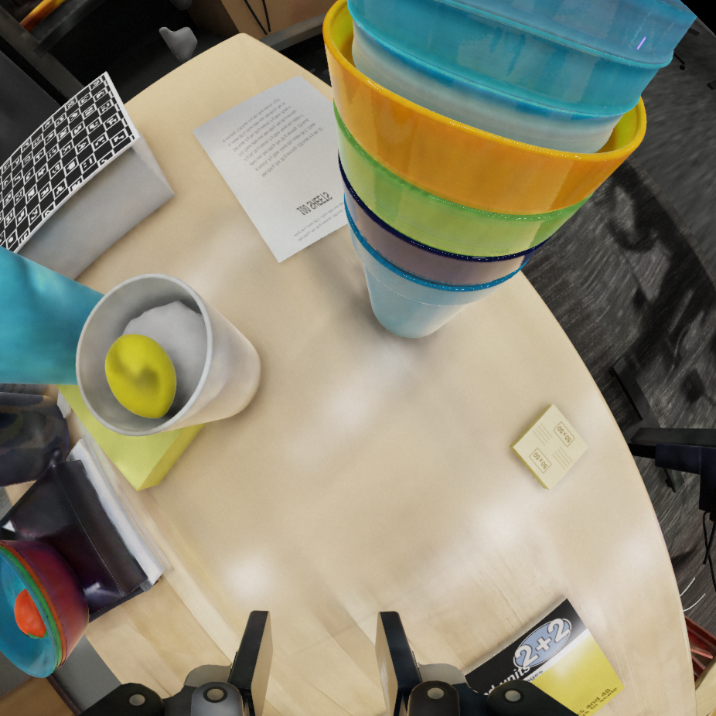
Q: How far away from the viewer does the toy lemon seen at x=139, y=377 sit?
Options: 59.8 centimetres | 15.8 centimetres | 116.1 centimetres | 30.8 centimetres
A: 15.8 centimetres
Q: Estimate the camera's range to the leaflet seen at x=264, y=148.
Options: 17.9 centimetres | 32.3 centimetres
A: 32.3 centimetres
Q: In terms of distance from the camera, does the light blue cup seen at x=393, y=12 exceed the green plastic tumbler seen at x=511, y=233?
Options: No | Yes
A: No
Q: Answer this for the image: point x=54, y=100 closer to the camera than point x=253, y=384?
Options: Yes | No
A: No
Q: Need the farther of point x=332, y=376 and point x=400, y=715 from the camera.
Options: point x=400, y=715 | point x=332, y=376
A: point x=332, y=376
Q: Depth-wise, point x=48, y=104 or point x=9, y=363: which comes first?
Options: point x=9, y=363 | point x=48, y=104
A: point x=9, y=363
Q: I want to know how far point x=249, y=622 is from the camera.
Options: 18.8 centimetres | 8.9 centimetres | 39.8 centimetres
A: 8.9 centimetres
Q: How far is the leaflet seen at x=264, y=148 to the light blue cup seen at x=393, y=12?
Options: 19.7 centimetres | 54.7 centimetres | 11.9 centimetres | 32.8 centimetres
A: 32.8 centimetres
